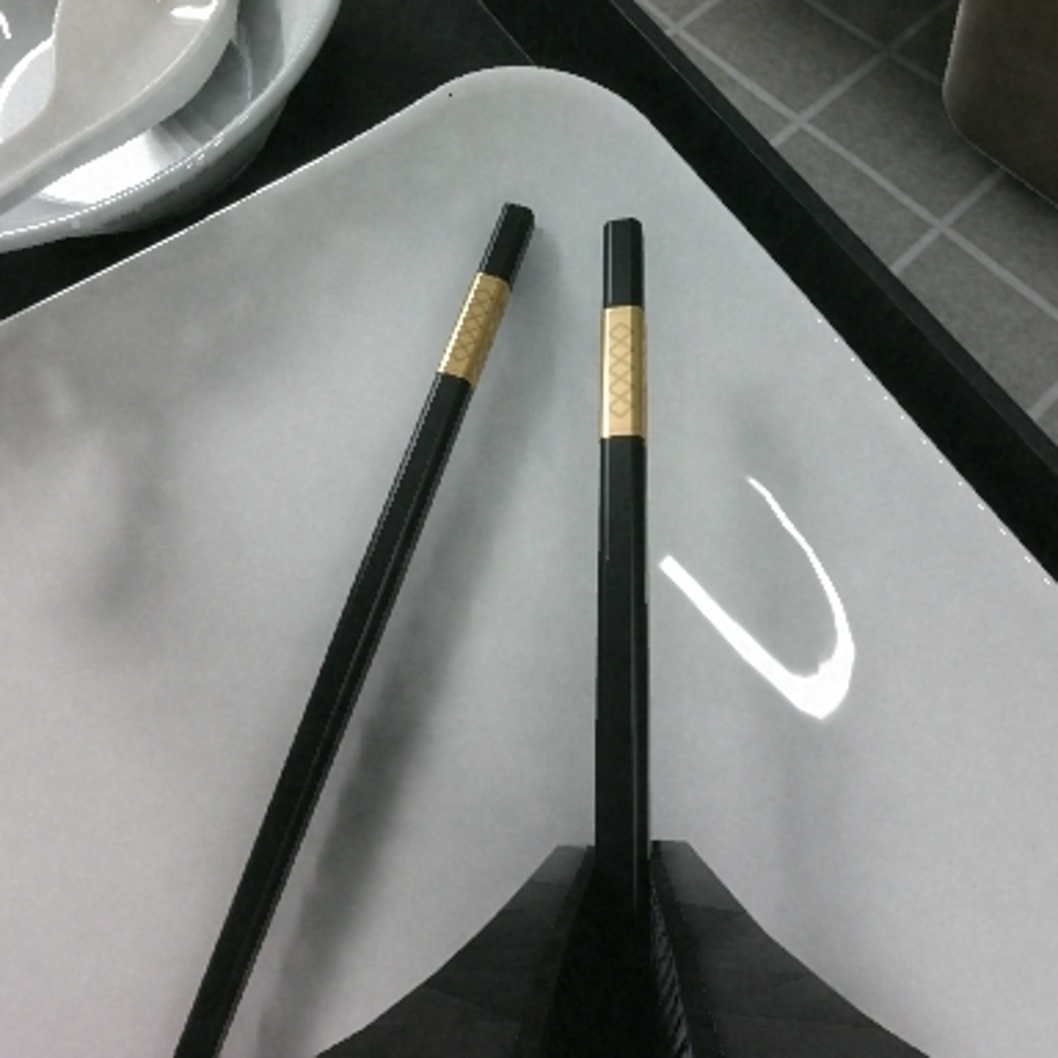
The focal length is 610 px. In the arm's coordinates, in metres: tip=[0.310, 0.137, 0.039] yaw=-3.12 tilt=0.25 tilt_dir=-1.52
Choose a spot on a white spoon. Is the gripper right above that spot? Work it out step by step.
White spoon: at (152, 75)
Going straight down, the gripper lands at: (624, 871)
Offset right in the picture ≈ -0.117 m
Offset up in the picture ≈ 0.177 m
Picture right, in the arm's axes = (cos(yaw), sin(yaw)) = (cos(-3.12), sin(-3.12)) = (-1.000, -0.022)
Picture up, in the arm's axes = (-sin(yaw), cos(yaw)) = (0.022, -1.000)
Move = offset right × picture right + offset up × picture up = -0.117 × (-1.000, -0.022) + 0.177 × (0.022, -1.000) = (0.121, -0.174) m
New position = tip + move = (0.310, 0.137) + (0.121, -0.174) = (0.431, -0.037) m
Distance to move = √(0.121² + (-0.174)²) = 0.212 m
Lined up (within 0.02 m)? 0.212 ≥ 0.02, so no
